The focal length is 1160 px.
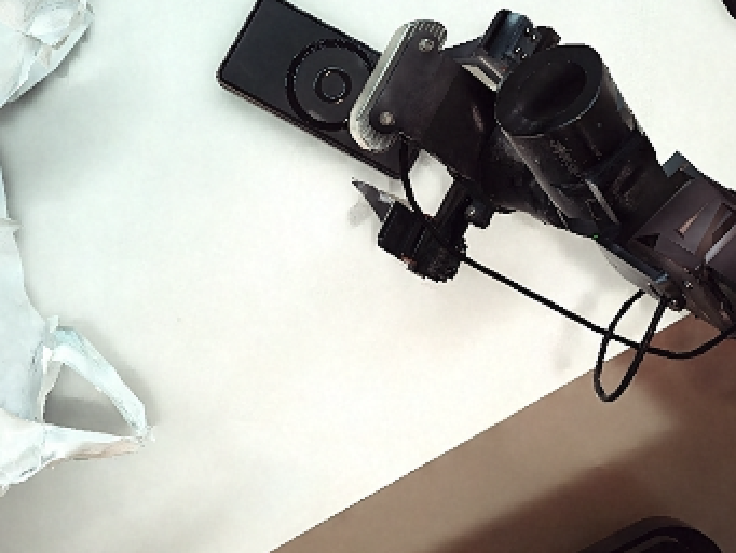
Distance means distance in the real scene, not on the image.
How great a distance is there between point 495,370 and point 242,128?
234 millimetres

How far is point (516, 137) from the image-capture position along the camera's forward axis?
56.8 cm

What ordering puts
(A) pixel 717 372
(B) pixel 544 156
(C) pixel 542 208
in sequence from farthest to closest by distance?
(A) pixel 717 372
(C) pixel 542 208
(B) pixel 544 156

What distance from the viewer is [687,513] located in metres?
1.502

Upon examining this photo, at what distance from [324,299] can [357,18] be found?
0.191 metres

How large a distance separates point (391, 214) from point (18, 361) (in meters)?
0.274

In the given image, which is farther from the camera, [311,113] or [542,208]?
[311,113]

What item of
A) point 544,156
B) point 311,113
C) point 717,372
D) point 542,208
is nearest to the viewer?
point 544,156

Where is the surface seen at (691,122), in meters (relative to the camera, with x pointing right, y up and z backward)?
(0.221, 0.106, -0.781)

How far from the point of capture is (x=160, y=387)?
782mm

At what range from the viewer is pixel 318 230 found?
0.784 meters

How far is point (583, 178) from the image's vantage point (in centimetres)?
57.9

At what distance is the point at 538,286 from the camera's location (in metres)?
0.778

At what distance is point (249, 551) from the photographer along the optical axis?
0.774m

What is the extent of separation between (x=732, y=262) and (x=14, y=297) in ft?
1.553

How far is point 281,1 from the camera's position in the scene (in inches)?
30.59

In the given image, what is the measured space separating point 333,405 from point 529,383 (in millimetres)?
131

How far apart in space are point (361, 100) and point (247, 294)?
0.193 meters

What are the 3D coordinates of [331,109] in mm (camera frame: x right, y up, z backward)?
(-24, 110, -770)

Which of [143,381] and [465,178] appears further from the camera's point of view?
[143,381]

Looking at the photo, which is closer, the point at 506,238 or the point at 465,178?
the point at 465,178

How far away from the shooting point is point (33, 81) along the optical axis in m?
0.781

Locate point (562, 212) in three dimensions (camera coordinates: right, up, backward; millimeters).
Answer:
(106, 35, -628)
